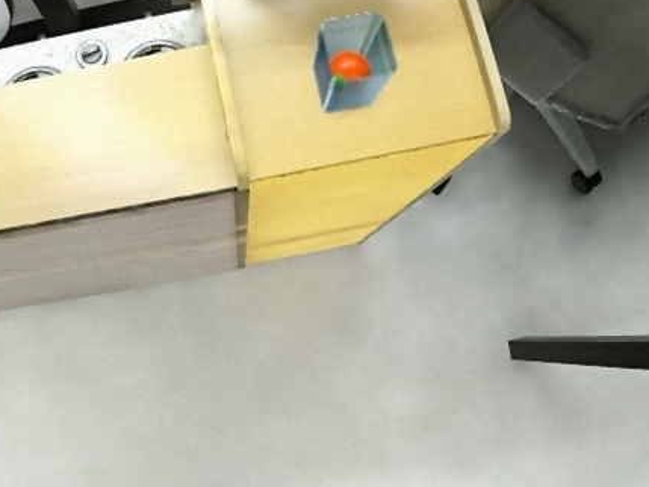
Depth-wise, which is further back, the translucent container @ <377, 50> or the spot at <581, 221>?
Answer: the spot at <581, 221>
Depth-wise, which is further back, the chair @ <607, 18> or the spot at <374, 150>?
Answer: the chair @ <607, 18>
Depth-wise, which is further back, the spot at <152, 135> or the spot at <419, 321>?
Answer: the spot at <419, 321>
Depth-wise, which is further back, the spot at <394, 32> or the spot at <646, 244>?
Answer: the spot at <646, 244>
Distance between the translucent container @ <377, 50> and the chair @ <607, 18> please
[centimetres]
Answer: approximately 51.6 centimeters
